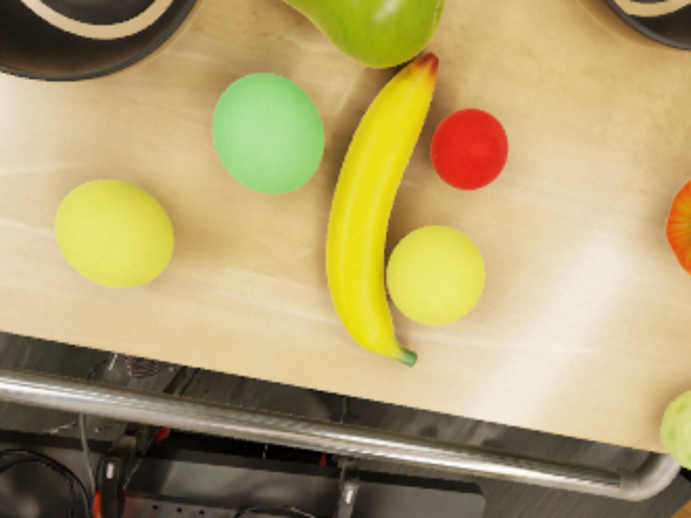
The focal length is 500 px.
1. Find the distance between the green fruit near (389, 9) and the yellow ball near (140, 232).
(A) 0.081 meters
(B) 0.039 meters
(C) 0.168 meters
C
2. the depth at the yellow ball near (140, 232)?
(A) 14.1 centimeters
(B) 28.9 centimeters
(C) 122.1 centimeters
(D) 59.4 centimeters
B
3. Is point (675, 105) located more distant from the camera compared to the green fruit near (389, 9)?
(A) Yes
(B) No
A
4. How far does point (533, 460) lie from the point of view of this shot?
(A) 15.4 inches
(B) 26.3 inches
A
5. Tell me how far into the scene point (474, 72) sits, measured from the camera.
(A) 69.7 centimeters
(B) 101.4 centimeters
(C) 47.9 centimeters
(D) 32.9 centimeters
D
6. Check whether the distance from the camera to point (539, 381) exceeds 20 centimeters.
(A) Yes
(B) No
A
